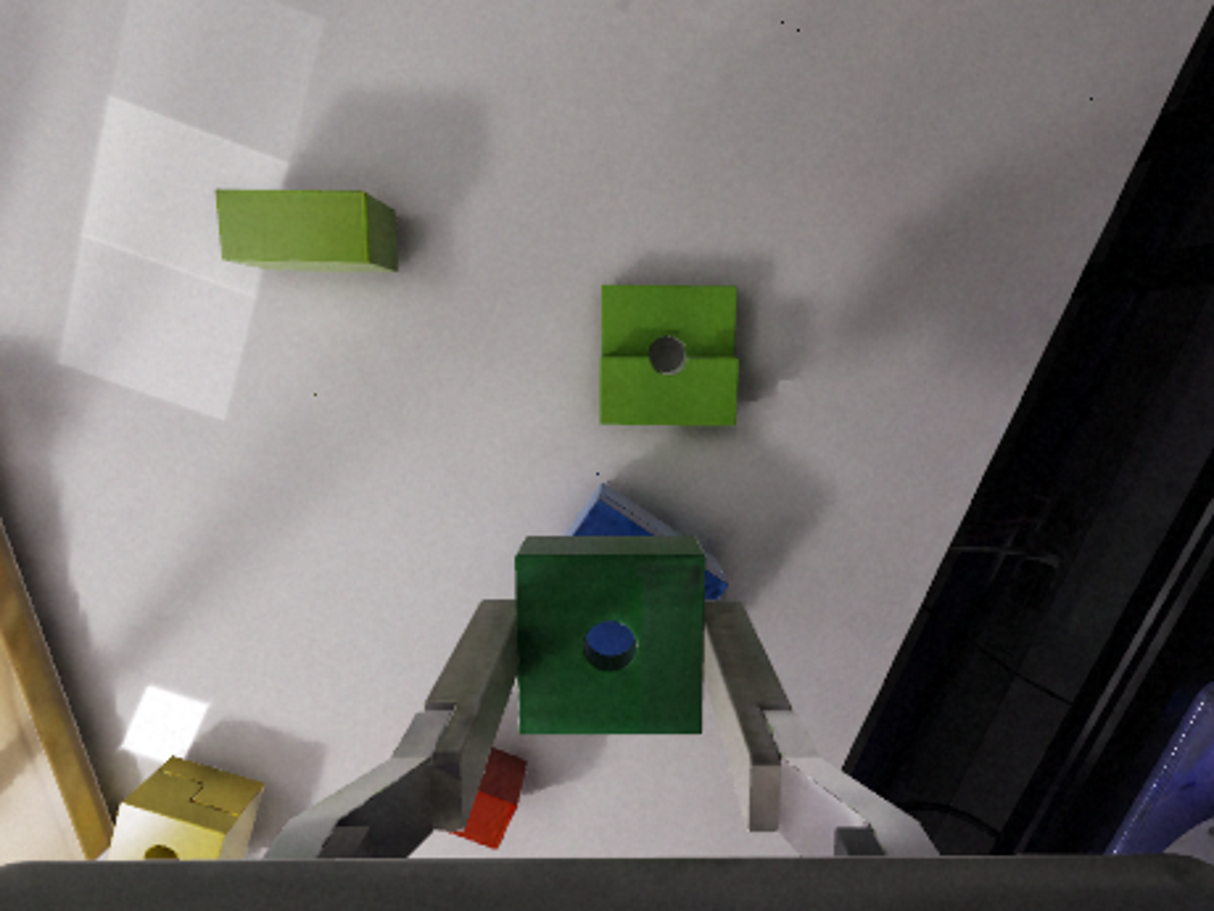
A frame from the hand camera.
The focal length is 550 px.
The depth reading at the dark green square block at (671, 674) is 17.4 cm.
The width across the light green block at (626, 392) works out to 5.8 cm.
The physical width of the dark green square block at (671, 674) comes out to 5.9 cm.
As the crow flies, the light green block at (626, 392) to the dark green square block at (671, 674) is 11.3 cm.
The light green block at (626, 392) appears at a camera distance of 23.5 cm.
